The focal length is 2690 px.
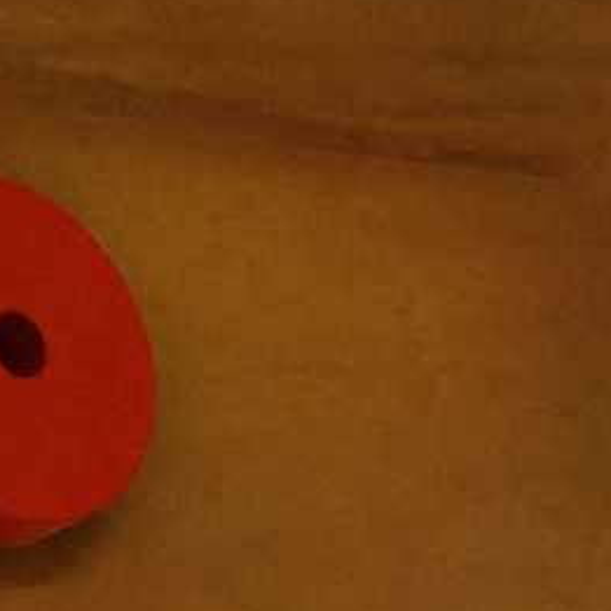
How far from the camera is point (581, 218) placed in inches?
14.08

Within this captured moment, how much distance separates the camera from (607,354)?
0.35 meters

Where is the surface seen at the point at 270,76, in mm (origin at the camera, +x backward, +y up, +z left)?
(-321, 27, 4)

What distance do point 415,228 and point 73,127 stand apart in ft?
0.18

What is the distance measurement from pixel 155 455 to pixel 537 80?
101 millimetres

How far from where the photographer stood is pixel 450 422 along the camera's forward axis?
323mm

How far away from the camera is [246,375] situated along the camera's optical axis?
0.30m

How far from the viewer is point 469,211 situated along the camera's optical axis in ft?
1.12

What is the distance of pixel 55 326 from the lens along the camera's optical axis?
0.27 m

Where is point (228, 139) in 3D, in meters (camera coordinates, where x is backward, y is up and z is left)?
(-0.312, 0.019, 0.009)

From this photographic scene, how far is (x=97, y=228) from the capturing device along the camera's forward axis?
0.29m

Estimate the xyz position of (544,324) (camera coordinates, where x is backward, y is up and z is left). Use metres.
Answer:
(-0.343, -0.002, -0.031)

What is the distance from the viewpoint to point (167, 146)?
0.996 feet

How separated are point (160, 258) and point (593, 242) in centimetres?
8.2

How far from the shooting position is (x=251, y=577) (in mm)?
289
